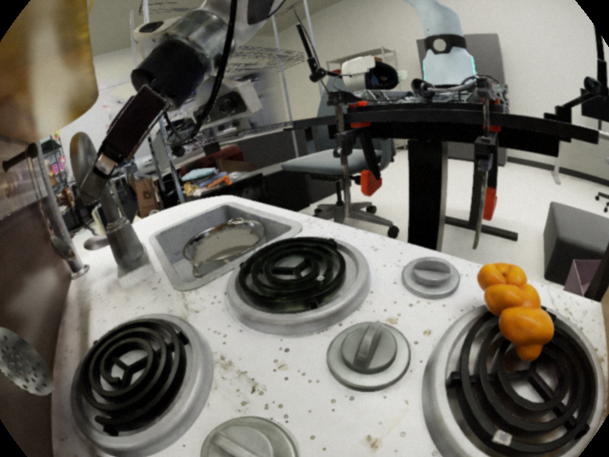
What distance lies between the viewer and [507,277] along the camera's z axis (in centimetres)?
12.0

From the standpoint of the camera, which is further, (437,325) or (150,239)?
(150,239)

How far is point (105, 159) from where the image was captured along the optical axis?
0.502ft

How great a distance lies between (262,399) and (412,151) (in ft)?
1.514

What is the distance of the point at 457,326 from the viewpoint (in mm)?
128

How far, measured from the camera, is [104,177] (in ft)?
0.549

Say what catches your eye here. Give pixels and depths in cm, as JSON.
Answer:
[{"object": "white vr headset", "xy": [380, 74], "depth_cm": 64.0}, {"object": "orange lumpy food", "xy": [508, 286], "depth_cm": 10.9}, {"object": "hob knob", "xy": [361, 357], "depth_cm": 12.1}]

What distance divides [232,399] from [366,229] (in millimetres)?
1467

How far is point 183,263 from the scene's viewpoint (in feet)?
1.384

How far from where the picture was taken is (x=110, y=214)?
245 mm

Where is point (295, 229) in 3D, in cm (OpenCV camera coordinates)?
(-1.1, 0.1, 32.1)

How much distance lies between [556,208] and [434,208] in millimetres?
1213

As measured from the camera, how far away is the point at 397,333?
144 mm

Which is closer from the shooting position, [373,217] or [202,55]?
[202,55]

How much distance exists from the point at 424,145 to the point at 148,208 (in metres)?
1.674

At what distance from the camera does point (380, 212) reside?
1.724m

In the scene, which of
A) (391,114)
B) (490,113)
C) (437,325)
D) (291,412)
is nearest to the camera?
(291,412)

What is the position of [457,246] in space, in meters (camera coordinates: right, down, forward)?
(0.839, 0.097, 1.162)
